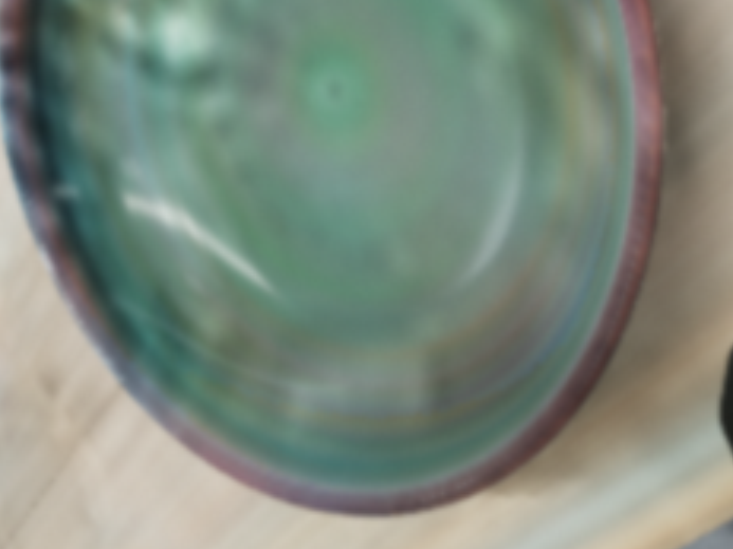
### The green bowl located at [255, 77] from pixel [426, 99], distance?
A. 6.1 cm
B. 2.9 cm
A. 6.1 cm

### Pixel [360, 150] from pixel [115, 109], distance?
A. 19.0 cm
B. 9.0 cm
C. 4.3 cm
B. 9.0 cm

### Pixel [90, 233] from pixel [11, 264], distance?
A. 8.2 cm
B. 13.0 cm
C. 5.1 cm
B. 13.0 cm

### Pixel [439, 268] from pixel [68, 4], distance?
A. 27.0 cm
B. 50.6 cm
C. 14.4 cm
C. 14.4 cm

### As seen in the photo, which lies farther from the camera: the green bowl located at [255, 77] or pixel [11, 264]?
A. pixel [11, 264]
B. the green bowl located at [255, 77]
A. pixel [11, 264]

